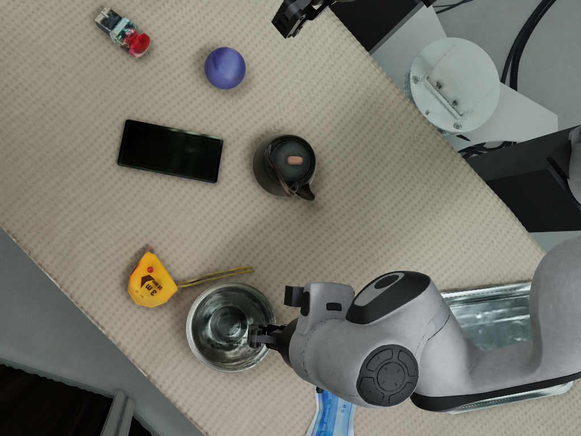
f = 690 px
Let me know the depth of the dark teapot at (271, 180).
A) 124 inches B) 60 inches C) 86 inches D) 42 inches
D) 42 inches
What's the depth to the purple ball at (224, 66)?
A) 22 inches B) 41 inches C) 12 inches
B) 41 inches
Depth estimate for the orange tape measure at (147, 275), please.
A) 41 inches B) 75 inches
A) 41 inches
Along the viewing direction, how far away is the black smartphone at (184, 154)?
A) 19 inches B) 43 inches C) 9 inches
B) 43 inches
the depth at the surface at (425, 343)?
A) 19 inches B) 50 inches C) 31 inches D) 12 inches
C) 31 inches
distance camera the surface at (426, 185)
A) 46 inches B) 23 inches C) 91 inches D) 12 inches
A) 46 inches
